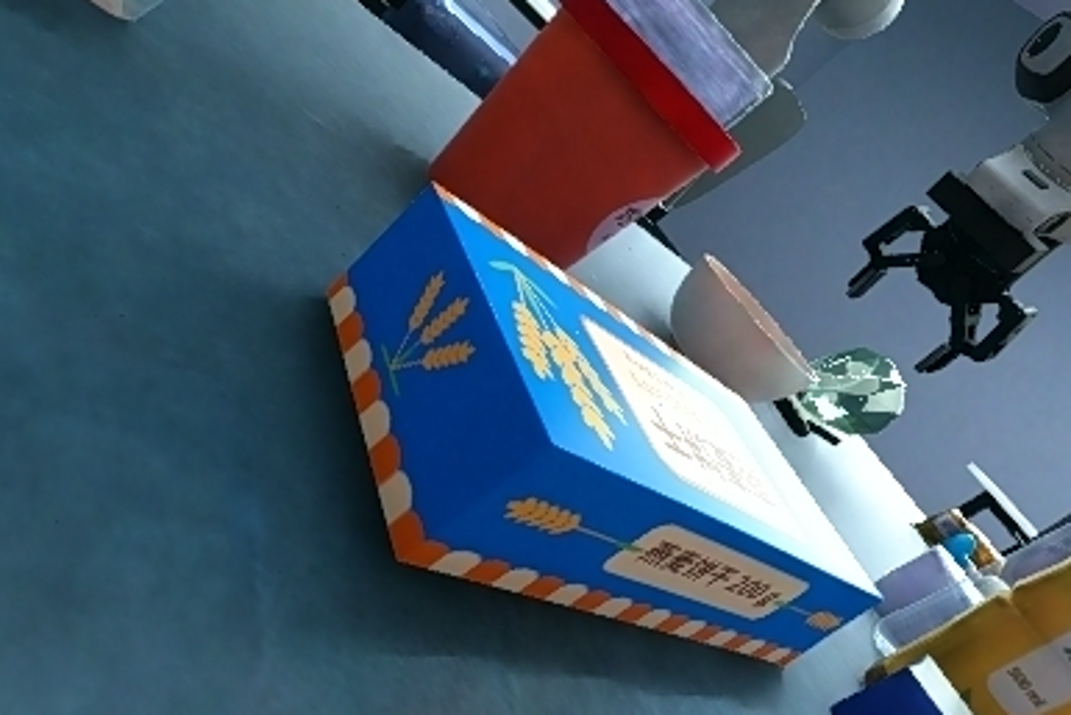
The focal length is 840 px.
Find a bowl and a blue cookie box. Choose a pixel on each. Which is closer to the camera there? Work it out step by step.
Bowl: at (707, 332), depth ≈ 56.4 cm
Blue cookie box: at (549, 499), depth ≈ 18.6 cm
Depths: 18.6 < 56.4
Closer: blue cookie box
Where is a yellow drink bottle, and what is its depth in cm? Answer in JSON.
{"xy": [1066, 674], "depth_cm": 33.6}
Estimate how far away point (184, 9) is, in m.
0.329
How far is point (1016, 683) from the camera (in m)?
0.344
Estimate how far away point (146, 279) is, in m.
0.191
